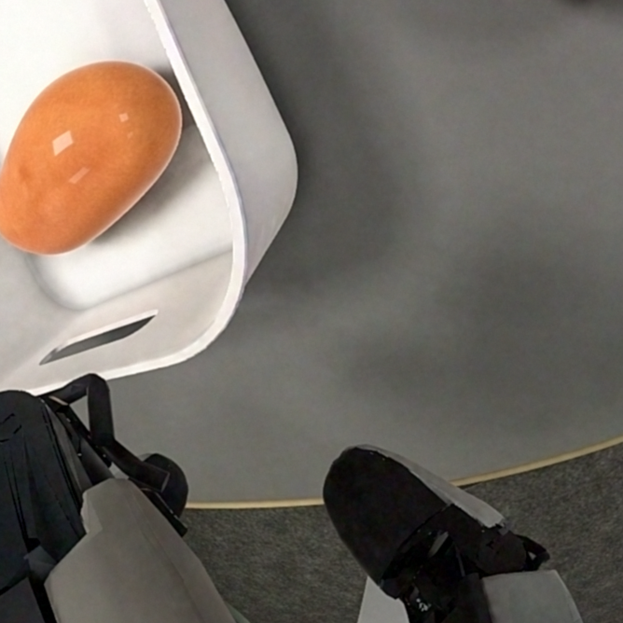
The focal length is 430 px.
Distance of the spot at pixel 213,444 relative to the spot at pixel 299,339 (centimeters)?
It comes to 10.1 cm.
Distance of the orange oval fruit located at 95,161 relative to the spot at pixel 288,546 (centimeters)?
It comes to 175.4 cm.
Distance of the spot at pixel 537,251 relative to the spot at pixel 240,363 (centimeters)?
It comes to 15.5 cm.
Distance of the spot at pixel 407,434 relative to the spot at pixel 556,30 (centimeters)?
It comes to 20.1 cm.
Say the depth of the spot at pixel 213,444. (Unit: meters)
About 0.256 m from the camera.
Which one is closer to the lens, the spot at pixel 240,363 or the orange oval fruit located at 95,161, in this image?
I'd say the orange oval fruit located at 95,161.
